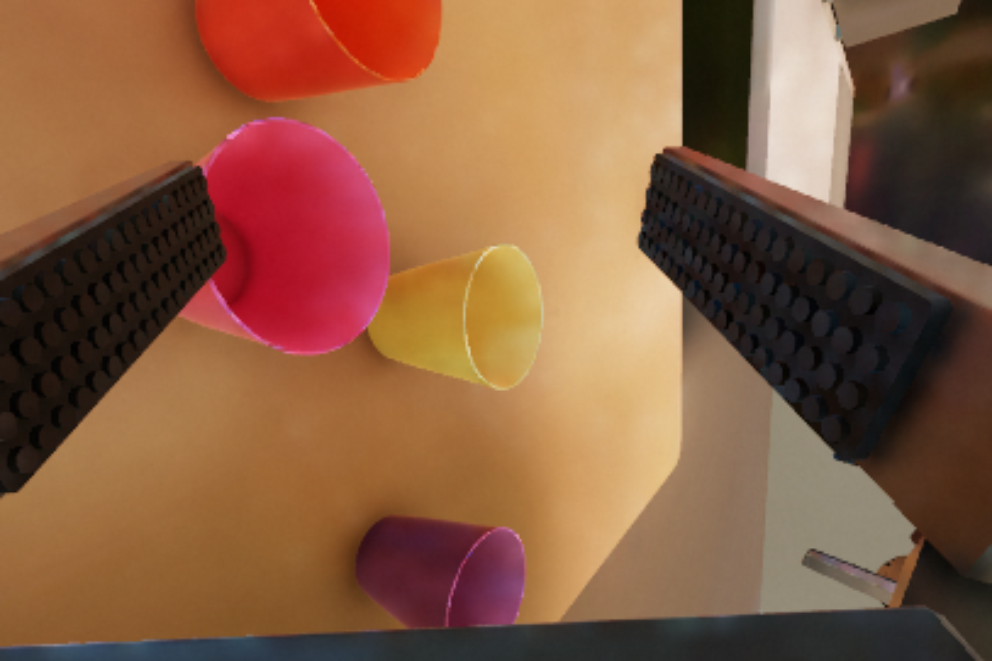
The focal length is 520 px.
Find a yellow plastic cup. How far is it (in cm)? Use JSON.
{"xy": [444, 303], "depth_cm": 25.7}
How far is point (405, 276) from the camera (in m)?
0.292
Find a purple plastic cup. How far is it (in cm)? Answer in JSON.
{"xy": [447, 557], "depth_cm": 27.2}
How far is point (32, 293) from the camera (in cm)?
6.0
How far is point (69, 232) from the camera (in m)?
0.070
